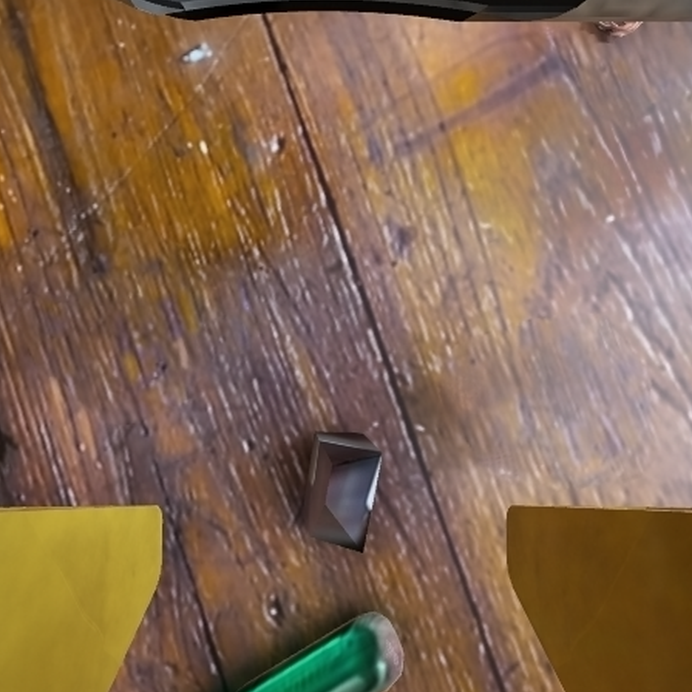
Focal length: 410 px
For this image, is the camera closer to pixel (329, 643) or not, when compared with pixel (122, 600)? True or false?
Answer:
False
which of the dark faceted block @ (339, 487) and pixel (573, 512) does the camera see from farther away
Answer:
dark faceted block @ (339, 487)
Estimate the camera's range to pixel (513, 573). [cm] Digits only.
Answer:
8.5
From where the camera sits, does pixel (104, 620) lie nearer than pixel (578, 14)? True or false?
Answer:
False
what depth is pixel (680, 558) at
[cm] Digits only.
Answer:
4.8
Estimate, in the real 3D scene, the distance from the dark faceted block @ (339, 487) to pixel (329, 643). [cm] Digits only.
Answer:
5.3
